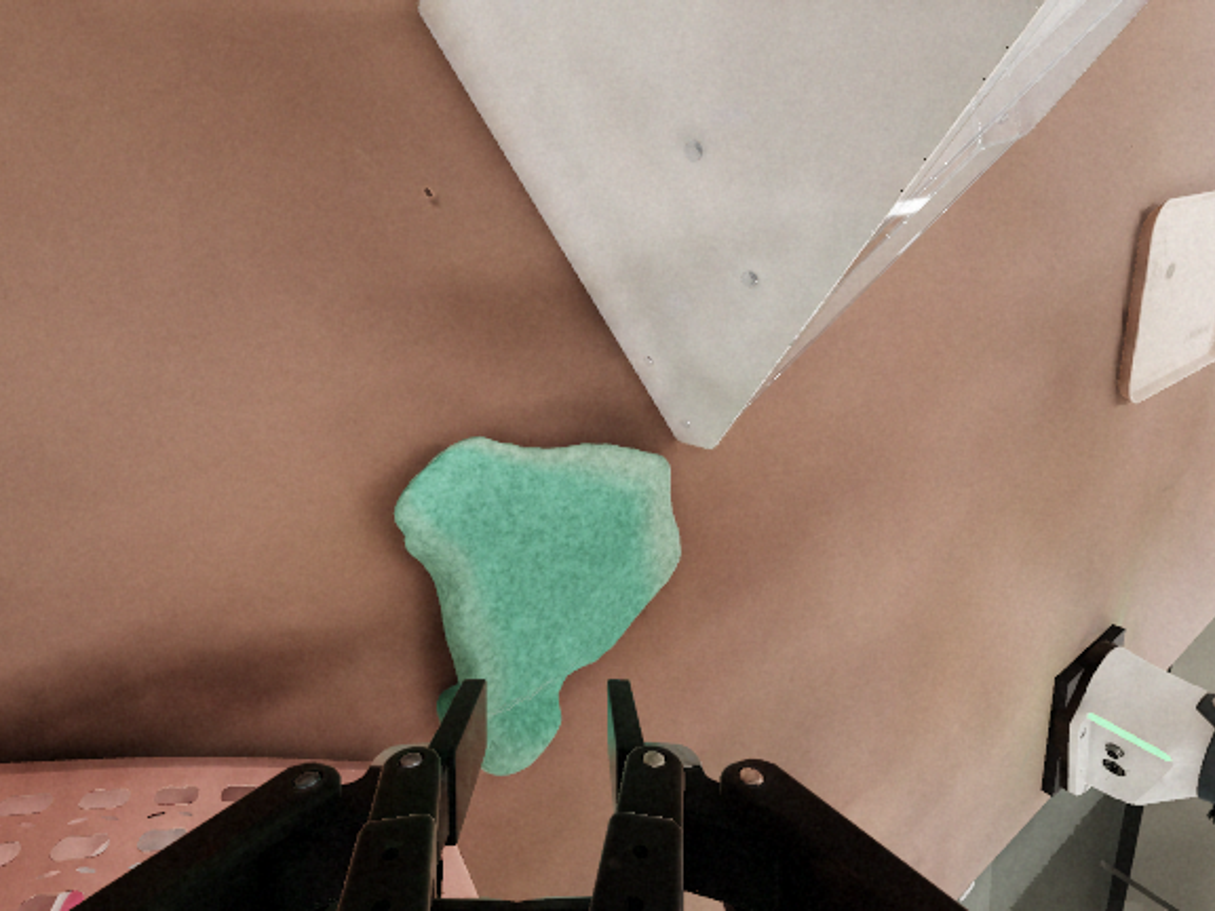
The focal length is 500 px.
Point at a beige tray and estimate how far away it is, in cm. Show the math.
Pixel: (1192, 235)
Endpoints: (1163, 389), (1202, 192)
Span in the image = sqrt((1202 - 1163)**2 + (389 - 192)**2) = 201 px
True span ~ 22.5 cm
Distance from the camera = focal length * true span / span in the image = 500 * 22.5 / 201 = 56.0 cm
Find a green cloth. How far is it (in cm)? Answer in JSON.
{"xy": [513, 585], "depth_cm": 24.2}
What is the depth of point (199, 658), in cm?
21.2
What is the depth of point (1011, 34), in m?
0.085
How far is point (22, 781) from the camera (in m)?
0.178
